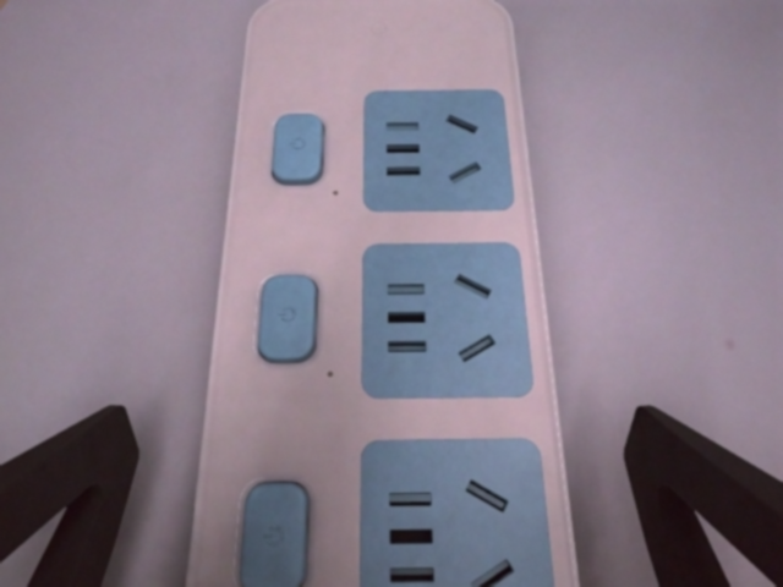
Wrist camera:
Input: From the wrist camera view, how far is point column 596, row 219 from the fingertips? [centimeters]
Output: Approximately 8.9 centimeters.
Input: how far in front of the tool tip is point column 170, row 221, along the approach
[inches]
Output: Looks like 2.5 inches.
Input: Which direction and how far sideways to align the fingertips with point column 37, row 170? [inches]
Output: Roughly 4.0 inches to the left for point column 37, row 170.
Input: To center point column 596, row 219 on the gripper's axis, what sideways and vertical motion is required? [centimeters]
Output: It's 5.9 centimeters to the right and 1.8 centimeters up in the gripper's frame.
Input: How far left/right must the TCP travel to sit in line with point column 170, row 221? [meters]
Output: Something like 0.060 meters to the left.
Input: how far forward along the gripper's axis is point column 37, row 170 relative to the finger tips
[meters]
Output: 0.077 meters along the approach axis.
